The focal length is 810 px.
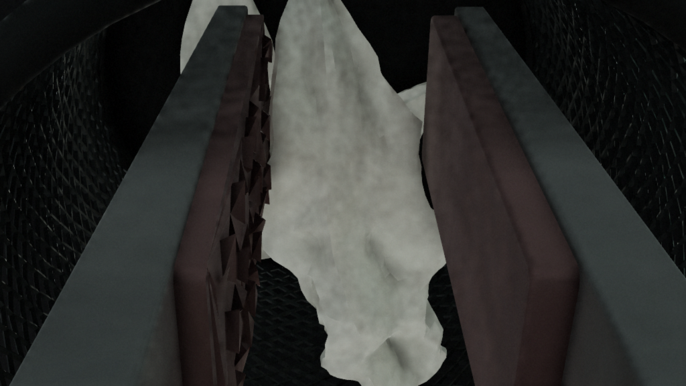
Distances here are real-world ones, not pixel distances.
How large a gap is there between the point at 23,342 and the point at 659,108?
0.276ft

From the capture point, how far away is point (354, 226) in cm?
10.3

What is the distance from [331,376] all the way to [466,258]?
7.6 cm

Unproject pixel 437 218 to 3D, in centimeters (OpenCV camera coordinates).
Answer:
(1.1, 0.3, 9.0)

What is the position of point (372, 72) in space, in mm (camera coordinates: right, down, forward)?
(4, -15, 99)

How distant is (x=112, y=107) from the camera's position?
0.154 meters

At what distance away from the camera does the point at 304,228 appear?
0.336 ft

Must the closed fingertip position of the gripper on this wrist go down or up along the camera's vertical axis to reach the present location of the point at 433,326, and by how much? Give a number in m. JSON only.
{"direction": "down", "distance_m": 0.032}

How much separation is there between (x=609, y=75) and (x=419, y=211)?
0.035m

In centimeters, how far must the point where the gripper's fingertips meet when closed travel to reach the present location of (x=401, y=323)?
3.3

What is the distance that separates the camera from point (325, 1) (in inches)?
3.71

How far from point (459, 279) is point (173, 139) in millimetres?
30

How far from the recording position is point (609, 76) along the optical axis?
0.114m

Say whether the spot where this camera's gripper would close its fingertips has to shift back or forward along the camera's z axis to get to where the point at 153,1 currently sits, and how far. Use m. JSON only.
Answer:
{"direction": "back", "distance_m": 0.044}

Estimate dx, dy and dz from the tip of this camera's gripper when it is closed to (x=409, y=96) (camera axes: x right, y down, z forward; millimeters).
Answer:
(11, -5, 47)

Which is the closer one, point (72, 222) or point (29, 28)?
point (29, 28)

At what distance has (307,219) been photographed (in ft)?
0.330

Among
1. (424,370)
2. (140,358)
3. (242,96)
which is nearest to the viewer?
(140,358)

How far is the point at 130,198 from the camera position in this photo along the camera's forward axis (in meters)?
0.055

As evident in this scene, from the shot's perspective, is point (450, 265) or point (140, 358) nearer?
point (140, 358)

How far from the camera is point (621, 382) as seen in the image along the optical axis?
0.140 feet

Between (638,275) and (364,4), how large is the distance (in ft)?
0.357

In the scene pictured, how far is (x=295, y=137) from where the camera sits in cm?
9.4

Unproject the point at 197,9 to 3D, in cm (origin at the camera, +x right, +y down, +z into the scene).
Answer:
(-2.6, -3.2, 14.3)

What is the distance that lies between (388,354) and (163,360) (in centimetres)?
7.6

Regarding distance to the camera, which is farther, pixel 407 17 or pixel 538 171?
pixel 407 17

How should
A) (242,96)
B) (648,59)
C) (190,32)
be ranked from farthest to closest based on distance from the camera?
1. (190,32)
2. (648,59)
3. (242,96)
